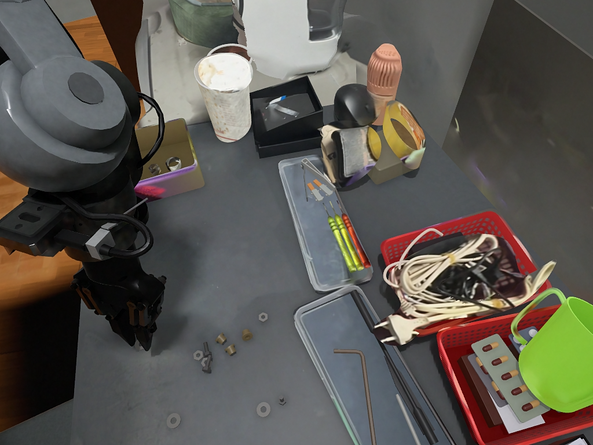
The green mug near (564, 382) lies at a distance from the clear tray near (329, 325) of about 256 millimeters.
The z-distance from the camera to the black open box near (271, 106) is 738 millimeters.
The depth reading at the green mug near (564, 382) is 402 millimeters.
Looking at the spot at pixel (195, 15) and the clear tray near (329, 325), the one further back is the spot at pixel (195, 15).
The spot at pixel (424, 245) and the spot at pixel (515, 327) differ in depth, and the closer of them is the spot at pixel (515, 327).
